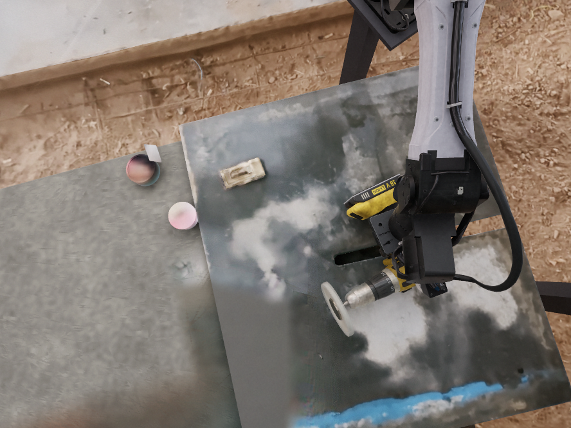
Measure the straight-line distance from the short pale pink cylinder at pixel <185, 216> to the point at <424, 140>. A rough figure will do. 47 centimetres
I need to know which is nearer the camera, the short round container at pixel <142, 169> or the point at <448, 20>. the point at <448, 20>
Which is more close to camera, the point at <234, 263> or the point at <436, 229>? the point at <436, 229>
